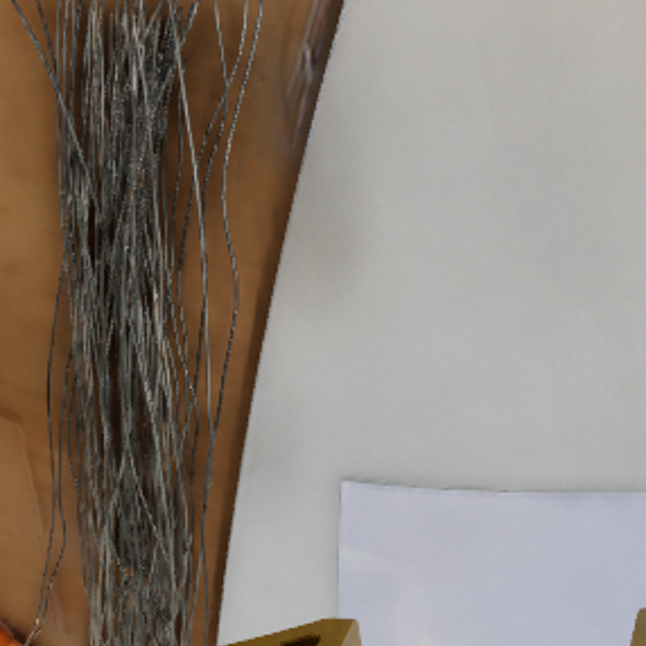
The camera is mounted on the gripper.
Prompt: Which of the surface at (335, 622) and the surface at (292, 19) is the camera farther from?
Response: The surface at (292, 19).

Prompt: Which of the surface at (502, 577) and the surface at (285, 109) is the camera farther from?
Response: The surface at (502, 577).

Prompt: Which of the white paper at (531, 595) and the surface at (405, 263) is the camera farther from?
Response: The white paper at (531, 595).

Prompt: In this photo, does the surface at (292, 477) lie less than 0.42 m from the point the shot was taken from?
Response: Yep.

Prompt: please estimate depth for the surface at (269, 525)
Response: 0.200 m.

